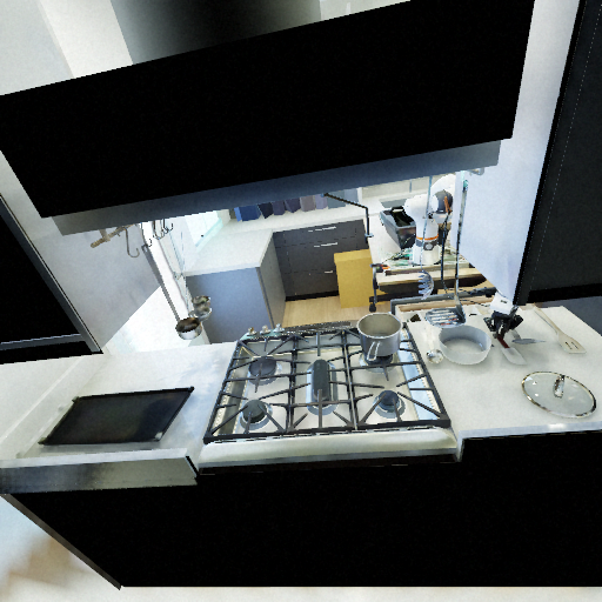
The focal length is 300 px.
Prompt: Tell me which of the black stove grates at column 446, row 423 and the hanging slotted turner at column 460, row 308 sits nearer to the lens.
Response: It's the hanging slotted turner.

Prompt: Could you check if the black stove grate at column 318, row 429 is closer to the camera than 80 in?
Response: yes

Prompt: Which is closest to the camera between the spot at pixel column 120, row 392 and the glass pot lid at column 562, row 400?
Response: That would be the glass pot lid at column 562, row 400.

